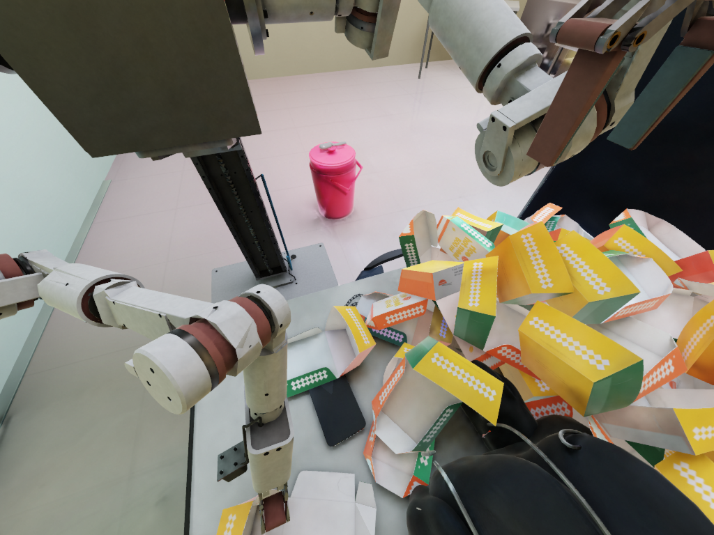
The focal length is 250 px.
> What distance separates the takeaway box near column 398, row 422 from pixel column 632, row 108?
46 cm
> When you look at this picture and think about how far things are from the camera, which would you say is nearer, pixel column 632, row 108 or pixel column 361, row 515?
Pixel column 632, row 108
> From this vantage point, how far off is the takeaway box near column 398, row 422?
41 cm
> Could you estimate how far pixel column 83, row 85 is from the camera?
34 cm
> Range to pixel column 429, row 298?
44 cm
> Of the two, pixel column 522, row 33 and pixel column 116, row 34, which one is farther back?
Pixel column 116, row 34
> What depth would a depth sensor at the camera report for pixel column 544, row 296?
35 cm
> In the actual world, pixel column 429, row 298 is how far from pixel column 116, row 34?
57 cm
